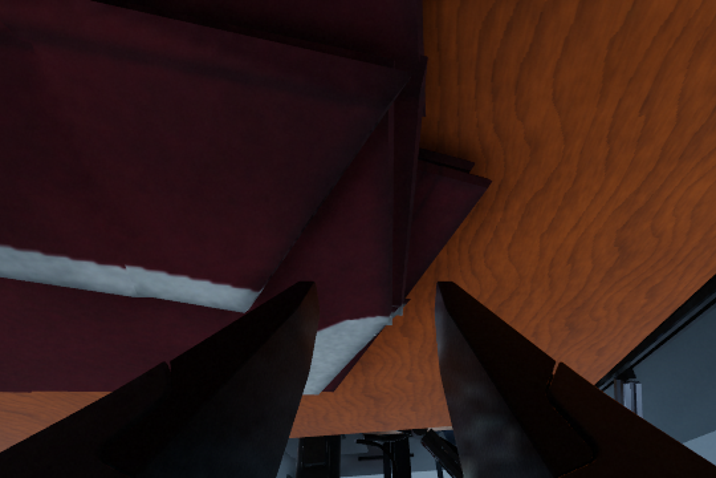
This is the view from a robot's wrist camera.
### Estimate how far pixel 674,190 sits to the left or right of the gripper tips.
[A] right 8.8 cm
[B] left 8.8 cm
[A] right 8.8 cm

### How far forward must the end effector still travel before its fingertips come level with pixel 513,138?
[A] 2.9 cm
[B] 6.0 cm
[A] 2.9 cm

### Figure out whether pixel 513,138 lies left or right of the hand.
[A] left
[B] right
[B] right

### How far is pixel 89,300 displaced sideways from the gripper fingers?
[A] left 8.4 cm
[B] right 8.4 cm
[A] left 8.4 cm

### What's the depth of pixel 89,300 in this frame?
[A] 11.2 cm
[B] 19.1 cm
[A] 11.2 cm

